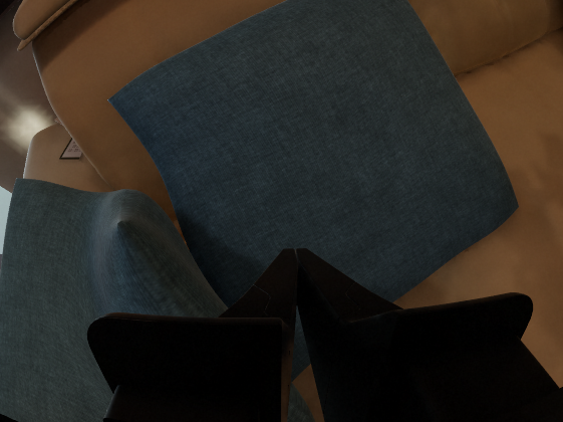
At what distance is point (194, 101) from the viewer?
0.28 metres

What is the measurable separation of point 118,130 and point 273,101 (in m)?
0.28

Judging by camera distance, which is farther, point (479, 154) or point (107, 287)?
point (479, 154)

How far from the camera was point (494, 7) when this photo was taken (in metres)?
0.41

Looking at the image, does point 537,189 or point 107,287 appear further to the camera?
point 537,189

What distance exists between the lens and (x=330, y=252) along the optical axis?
0.974 ft

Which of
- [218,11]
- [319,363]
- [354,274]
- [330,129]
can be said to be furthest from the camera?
[218,11]

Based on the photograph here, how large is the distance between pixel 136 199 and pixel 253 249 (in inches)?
4.73

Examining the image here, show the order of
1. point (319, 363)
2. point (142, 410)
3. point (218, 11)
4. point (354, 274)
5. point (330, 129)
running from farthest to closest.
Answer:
point (218, 11), point (354, 274), point (330, 129), point (319, 363), point (142, 410)

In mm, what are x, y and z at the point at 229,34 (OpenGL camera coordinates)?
(-54, 183, -285)

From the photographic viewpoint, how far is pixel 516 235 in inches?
14.52

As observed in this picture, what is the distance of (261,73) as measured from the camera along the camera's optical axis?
27.1 cm

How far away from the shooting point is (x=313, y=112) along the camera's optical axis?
0.28 m

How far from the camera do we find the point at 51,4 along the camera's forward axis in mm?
295

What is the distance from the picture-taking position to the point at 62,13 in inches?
12.55

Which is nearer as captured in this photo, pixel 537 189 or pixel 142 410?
pixel 142 410

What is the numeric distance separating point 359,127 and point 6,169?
95.1 centimetres

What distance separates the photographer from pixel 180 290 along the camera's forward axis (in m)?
0.16

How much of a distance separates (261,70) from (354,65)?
0.303 ft

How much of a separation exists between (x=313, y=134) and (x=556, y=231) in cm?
41.3

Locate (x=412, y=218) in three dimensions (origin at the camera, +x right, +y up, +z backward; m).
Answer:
(0.137, -0.008, -0.305)

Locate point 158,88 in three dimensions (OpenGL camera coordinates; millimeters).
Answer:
(-131, 130, -296)

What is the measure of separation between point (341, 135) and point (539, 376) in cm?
26.9
